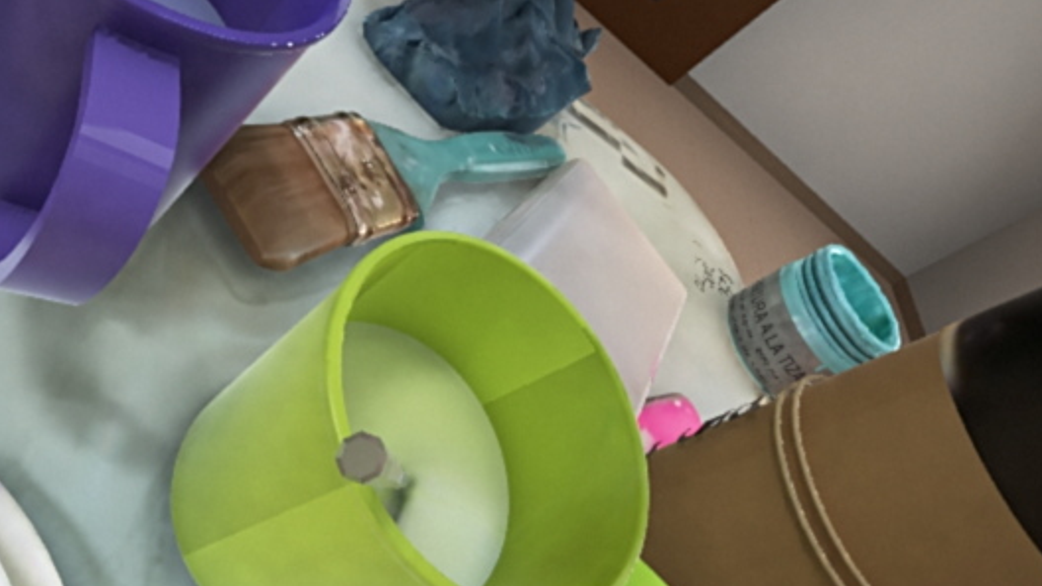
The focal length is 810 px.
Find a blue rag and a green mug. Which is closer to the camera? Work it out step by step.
Blue rag: at (531, 32), depth ~ 37.1 cm
Green mug: at (263, 498), depth ~ 15.6 cm
Depths: 15.6 < 37.1
Closer: green mug
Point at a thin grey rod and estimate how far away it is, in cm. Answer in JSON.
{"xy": [356, 452], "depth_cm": 7.6}
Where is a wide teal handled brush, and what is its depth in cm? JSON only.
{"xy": [316, 204], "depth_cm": 26.0}
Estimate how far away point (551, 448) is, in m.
0.207
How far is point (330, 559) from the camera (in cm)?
14.6
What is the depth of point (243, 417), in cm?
16.8
